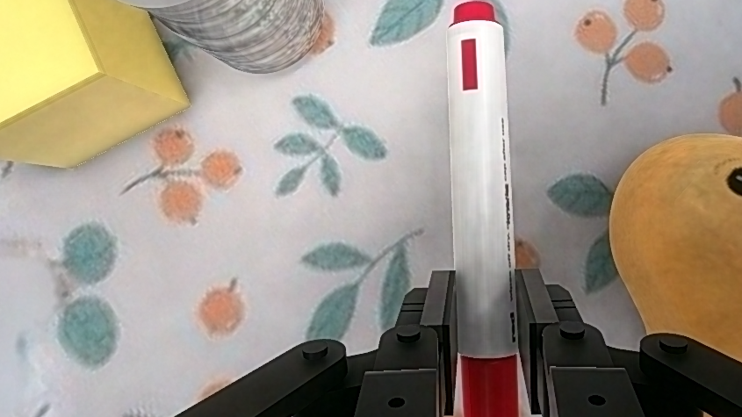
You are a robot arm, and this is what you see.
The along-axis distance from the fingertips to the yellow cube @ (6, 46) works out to 70 millimetres.
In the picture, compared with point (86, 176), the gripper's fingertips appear lower.
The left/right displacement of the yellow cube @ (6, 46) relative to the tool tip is 193 millimetres left.
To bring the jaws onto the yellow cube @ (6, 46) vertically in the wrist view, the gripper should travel 77 millimetres up.
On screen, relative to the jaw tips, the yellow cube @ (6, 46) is higher.
